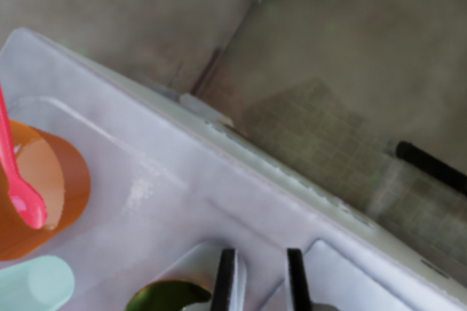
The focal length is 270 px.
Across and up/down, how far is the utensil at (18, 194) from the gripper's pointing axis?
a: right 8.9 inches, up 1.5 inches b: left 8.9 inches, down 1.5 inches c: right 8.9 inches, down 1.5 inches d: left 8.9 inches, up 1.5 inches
b
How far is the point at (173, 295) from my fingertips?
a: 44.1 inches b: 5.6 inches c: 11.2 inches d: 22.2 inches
b
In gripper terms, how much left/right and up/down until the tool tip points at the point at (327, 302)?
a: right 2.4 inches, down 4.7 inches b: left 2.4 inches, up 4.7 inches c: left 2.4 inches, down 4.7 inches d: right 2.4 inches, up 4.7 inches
a
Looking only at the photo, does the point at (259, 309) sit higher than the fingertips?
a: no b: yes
a
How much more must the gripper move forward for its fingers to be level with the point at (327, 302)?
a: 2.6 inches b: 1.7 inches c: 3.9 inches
a
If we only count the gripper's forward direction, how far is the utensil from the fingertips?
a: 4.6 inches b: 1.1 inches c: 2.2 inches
a
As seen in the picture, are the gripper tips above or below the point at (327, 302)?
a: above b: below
a
